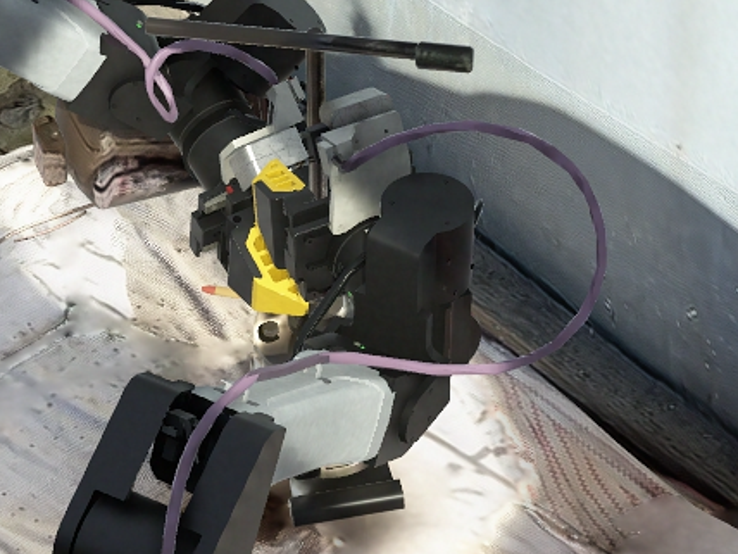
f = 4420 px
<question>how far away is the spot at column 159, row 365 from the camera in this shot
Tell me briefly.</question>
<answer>Its depth is about 10.2 feet.</answer>
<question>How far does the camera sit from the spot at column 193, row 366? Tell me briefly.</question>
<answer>Somewhere near 10.2 feet.</answer>
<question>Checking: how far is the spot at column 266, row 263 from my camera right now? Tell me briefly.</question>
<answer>About 9.6 feet from the camera.</answer>
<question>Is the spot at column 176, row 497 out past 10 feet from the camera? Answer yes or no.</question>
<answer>No</answer>
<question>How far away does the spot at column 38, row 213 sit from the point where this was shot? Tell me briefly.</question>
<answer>Depth: 10.6 feet.</answer>
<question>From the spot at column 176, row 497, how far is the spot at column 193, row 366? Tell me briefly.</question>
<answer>About 2.3 feet.</answer>
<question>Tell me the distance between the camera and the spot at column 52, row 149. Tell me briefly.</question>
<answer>The depth is 10.5 feet.</answer>
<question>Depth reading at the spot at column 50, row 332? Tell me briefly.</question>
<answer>About 10.3 feet.</answer>
